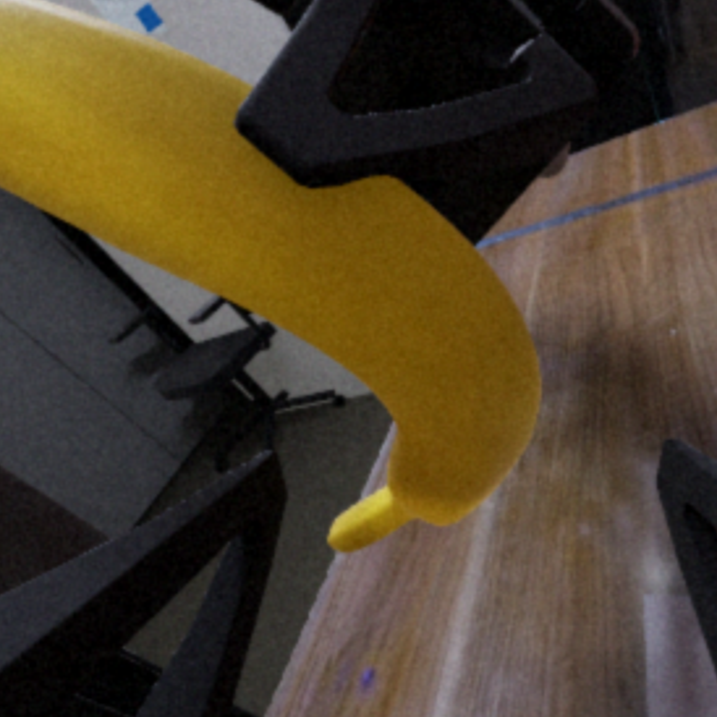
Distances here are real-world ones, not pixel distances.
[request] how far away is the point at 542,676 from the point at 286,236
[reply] ~24.1cm.
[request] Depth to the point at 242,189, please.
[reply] ~8.0cm.
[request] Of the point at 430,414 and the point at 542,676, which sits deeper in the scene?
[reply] The point at 542,676.
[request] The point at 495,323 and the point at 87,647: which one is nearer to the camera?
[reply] The point at 87,647.
